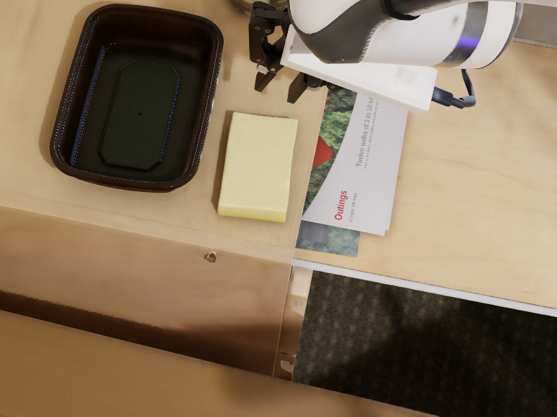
the black tray at <139, 76> width: 0.15 metres
breadth of the yellow sponge at <265, 137>: 0.07 metres
distance from camera to the yellow sponge at <265, 137>: 1.32 metres
dist the black tray at <139, 76> to the yellow sponge at <265, 137>: 0.16 metres
viewer distance to the black tray at <139, 76>: 1.37 metres
